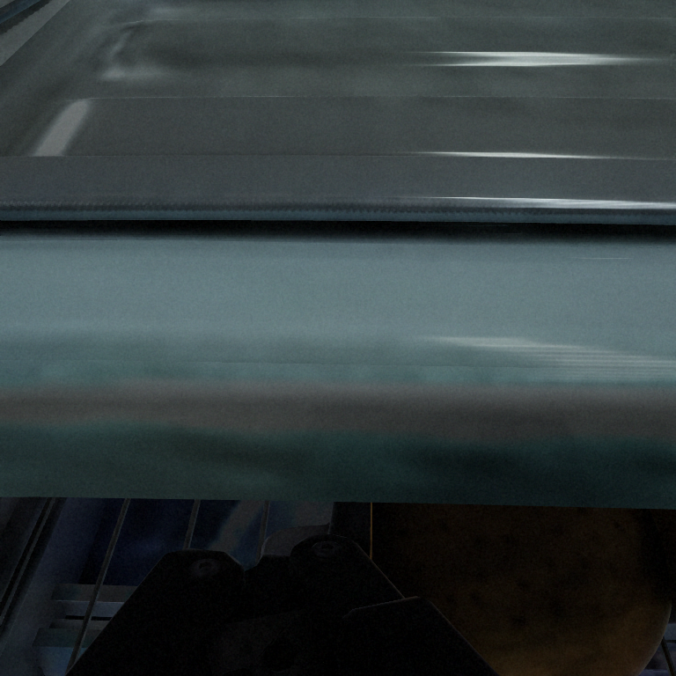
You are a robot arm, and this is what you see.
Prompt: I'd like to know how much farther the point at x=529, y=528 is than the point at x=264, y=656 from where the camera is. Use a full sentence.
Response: In this image, the point at x=529, y=528 is behind the point at x=264, y=656 by roughly 1.2 inches.

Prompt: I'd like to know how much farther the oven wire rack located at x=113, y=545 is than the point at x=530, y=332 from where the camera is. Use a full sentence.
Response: In this image, the oven wire rack located at x=113, y=545 is behind the point at x=530, y=332 by roughly 4.9 inches.

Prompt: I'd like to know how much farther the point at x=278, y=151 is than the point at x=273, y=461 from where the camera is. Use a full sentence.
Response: In this image, the point at x=278, y=151 is behind the point at x=273, y=461 by roughly 1.6 inches.

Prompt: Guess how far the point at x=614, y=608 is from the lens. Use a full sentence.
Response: In this image, the depth of the point at x=614, y=608 is roughly 5.5 inches.

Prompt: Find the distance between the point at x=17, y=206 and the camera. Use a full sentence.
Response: Looking through the camera, the point at x=17, y=206 is about 2.7 inches away.

